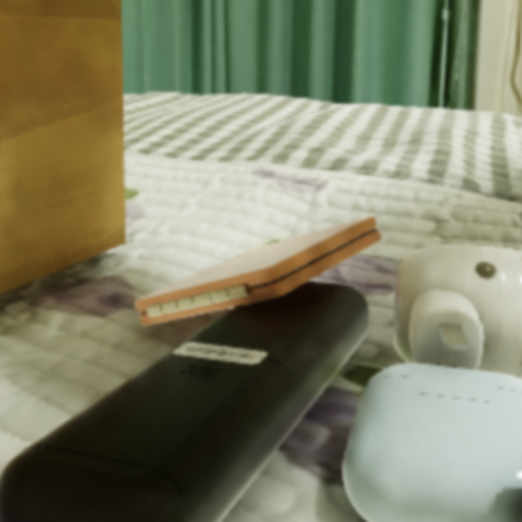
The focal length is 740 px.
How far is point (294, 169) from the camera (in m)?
0.428
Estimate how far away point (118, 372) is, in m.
0.242
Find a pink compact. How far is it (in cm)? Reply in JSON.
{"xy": [261, 270], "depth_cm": 23.4}
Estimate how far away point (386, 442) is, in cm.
17.6
